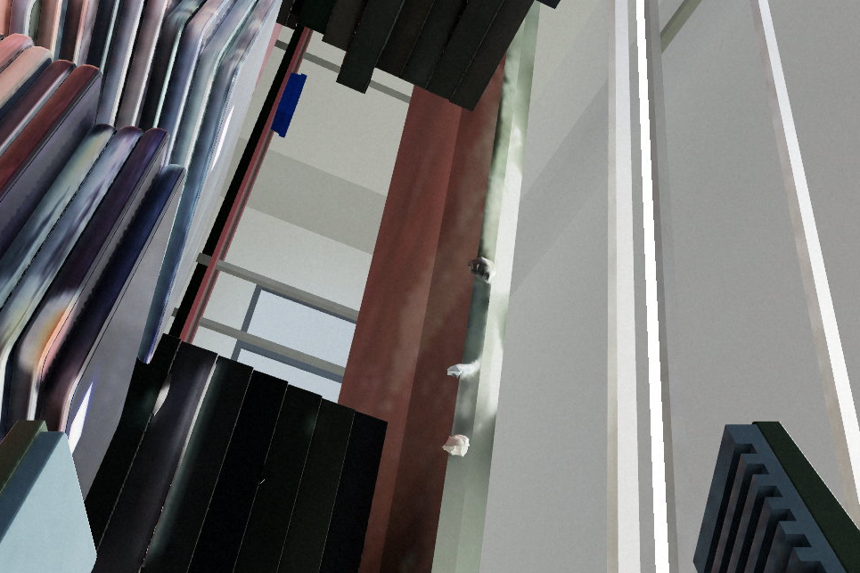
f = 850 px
| the thin rectangular slab at (6, 182) depth along approach from the fingertips | 0.209 meters |
| distance, fingertips to the spot at pixel (134, 113) | 0.405 meters |
| depth at the spot at pixel (199, 104) | 0.467 meters |
| jaw tips to the spot at pixel (58, 295) forward along the approach axis | 0.195 meters |
| the thin rectangular slab at (6, 182) lateral side relative to the gripper | Left |
